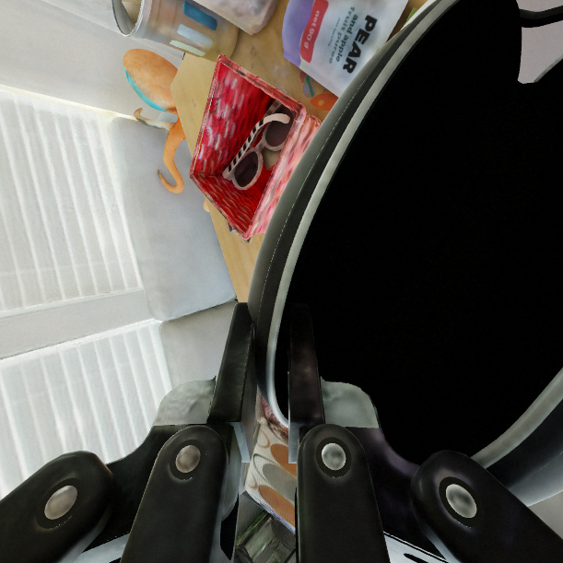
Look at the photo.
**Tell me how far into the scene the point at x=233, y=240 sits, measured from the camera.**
approximately 435 mm

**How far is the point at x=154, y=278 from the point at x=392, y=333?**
approximately 1208 mm

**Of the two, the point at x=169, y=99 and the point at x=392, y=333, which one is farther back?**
the point at x=169, y=99

